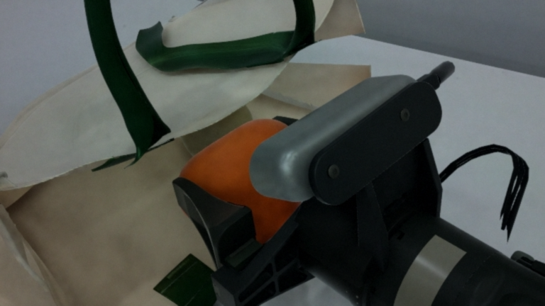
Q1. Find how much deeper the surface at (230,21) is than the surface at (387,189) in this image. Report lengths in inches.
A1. About 8.9 inches

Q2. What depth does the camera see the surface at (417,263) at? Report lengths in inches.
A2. About 9.9 inches

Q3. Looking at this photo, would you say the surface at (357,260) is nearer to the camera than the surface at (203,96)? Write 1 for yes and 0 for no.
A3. 1

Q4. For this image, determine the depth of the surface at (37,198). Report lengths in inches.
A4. About 17.4 inches

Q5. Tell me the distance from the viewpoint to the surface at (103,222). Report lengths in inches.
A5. About 16.8 inches

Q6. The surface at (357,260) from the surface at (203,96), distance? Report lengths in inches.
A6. About 7.9 inches

